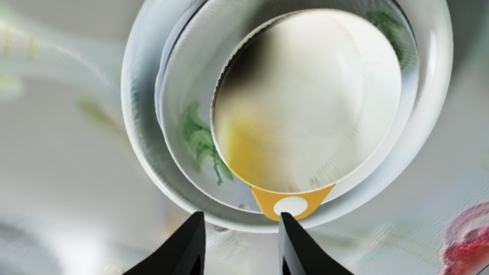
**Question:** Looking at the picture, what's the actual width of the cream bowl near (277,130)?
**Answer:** It's about 108 mm across.

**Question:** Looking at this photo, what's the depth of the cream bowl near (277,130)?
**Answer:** The camera is 240 mm from the cream bowl near (277,130).

